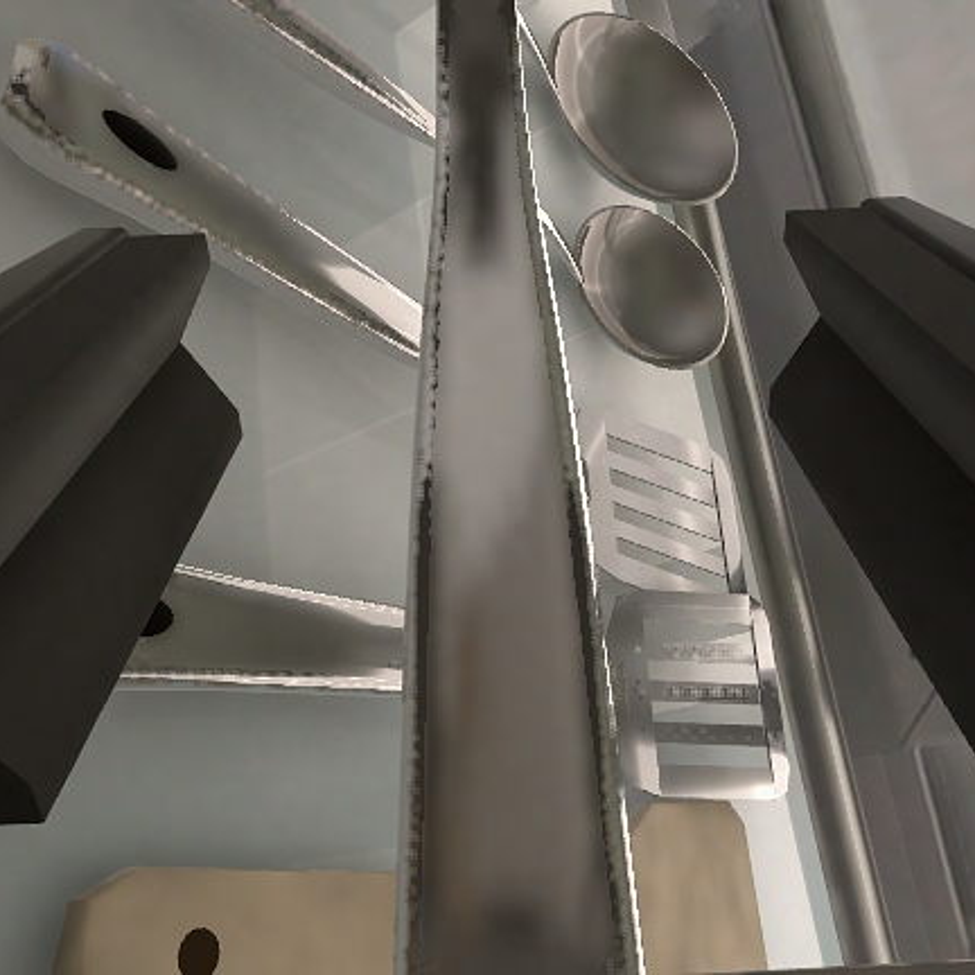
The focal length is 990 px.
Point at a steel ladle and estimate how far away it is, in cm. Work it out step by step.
Location: (615, 125)
Edges: (591, 11), (688, 205)
Span in the image = sqrt((688 - 591)**2 + (205 - 11)**2) = 217 px
Real span ~ 10.3 cm
Distance = focal length * real span / span in the image = 990 * 10.3 / 217 = 47.0 cm
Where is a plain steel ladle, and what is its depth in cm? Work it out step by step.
Location: (637, 287)
Edges: (606, 207), (692, 367)
Span in the image = sqrt((692 - 606)**2 + (367 - 207)**2) = 182 px
Real span ~ 7.8 cm
Distance = focal length * real span / span in the image = 990 * 7.8 / 182 = 42.4 cm
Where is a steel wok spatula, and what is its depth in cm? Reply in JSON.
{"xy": [484, 800], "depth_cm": 9.3}
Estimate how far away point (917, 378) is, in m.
0.068
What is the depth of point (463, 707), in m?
0.096
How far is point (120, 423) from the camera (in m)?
0.084
